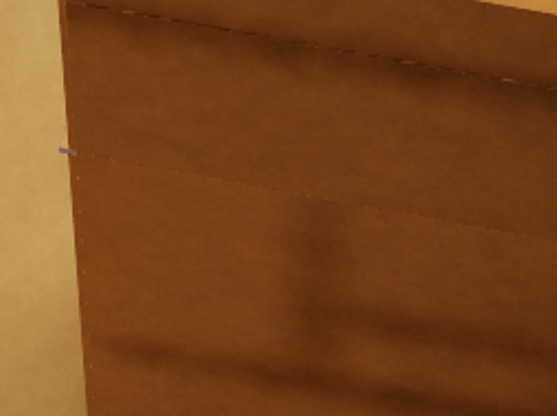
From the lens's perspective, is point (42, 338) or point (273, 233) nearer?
point (273, 233)

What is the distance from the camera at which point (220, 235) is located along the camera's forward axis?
181.88 inches

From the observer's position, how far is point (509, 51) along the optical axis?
418.5cm

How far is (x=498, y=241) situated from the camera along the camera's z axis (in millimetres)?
4505

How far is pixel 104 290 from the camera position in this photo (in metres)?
4.785

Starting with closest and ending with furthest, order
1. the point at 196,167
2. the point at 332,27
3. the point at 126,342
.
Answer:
the point at 332,27
the point at 196,167
the point at 126,342

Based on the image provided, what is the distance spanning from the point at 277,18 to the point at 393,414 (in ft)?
2.674

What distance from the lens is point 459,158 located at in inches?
172.26

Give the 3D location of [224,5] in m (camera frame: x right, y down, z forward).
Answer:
(-0.054, -0.205, 4.222)

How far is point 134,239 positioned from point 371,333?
0.296 meters

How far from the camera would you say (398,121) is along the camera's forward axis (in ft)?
14.231

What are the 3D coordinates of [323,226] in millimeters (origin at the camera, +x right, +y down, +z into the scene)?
(49, 20, 4556)

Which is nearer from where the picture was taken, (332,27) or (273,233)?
(332,27)

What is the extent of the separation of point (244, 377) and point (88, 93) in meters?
0.599

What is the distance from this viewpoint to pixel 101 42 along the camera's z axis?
4326 mm

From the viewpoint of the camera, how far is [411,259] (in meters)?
4.577

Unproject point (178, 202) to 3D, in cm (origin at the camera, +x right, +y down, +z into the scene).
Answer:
(-10.9, -0.6, 457.7)

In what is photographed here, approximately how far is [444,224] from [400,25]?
1.233 feet

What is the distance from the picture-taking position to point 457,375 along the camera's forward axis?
4.783 meters

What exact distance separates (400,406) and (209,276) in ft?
1.042

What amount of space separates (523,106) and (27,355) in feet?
3.646

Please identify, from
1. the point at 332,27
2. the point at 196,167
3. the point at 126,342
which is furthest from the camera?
the point at 126,342
